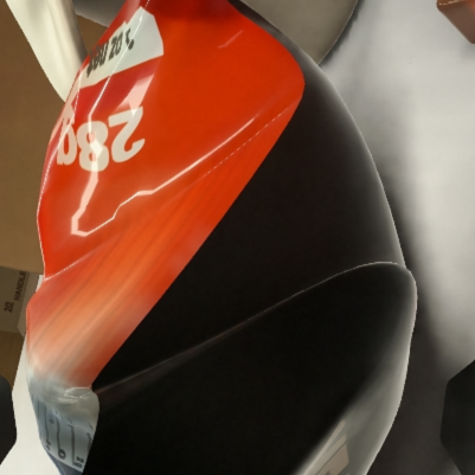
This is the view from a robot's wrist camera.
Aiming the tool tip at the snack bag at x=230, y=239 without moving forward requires 0.0 centimetres to the right and 2.8 centimetres up.
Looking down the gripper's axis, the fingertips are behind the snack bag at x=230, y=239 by 0.9 centimetres.
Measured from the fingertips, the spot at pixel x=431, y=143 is 8.7 centimetres away.
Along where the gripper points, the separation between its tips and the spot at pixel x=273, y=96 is 4.3 centimetres.
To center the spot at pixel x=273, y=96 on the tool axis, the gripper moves 1.0 centimetres to the right and 5.3 centimetres up.
